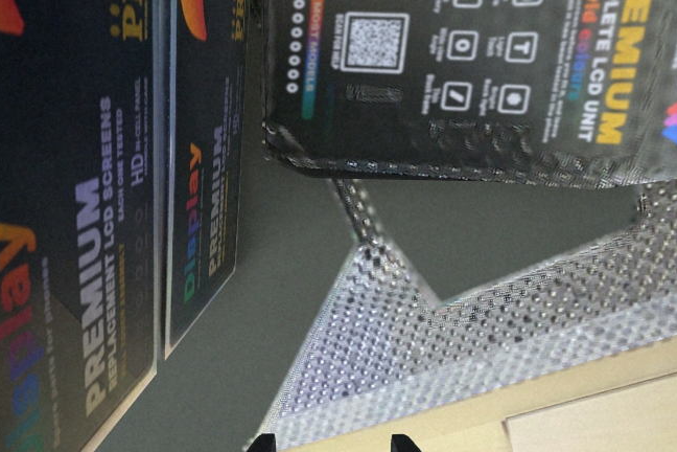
need to line the fingers up with the spot at pixel 609,297, which way, left or right?

Right

Please say distance from gripper finger tip until the spot at pixel 331,410.

23.0 centimetres

What distance along the pointing axis separates the jaws from the spot at pixel 609,297?

16.7 centimetres

